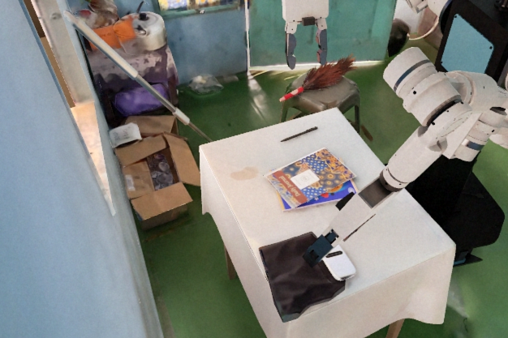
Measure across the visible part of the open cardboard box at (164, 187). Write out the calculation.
True span ≈ 43.2 cm
Opposite edges: (146, 137), (176, 218)
Span in the image = √((176 − 146)² + (218 − 137)²) = 86 px
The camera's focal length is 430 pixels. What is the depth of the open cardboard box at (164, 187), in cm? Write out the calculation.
Depth = focal length × true span ÷ span in the image = 430 × 43.2 ÷ 86 = 216.0 cm
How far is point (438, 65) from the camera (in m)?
1.478
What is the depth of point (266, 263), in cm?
106.9
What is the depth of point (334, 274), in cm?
102.8
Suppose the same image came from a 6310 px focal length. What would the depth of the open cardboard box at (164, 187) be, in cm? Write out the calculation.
Depth = focal length × true span ÷ span in the image = 6310 × 43.2 ÷ 86 = 3169.7 cm
